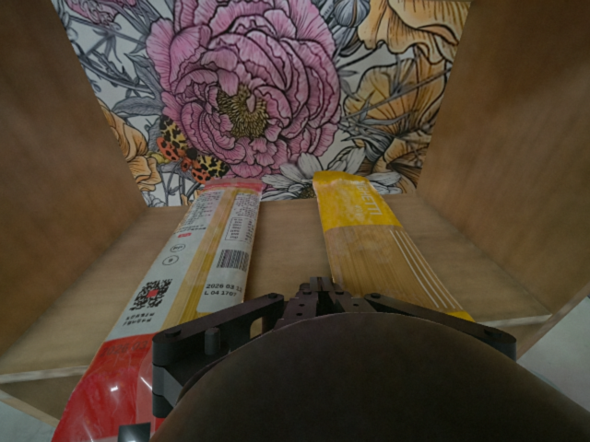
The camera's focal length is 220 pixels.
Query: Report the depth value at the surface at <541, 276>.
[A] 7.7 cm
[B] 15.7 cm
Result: B
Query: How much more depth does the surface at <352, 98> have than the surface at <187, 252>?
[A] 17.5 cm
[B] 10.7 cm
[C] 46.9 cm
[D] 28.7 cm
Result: A
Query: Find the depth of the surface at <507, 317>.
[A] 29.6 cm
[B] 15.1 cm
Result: B
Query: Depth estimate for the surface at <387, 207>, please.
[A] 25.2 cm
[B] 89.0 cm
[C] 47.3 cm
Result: A
